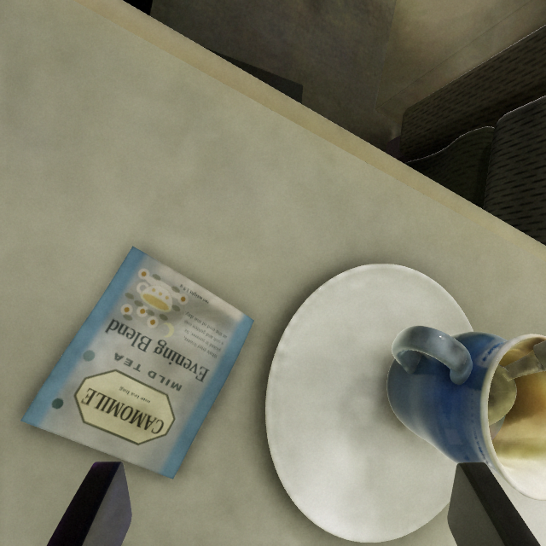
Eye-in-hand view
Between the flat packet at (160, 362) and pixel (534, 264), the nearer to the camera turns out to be the flat packet at (160, 362).
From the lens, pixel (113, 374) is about 0.154 m away.
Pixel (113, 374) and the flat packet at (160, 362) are 0.019 m apart.
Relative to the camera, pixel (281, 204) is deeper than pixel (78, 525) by 0.118 m.
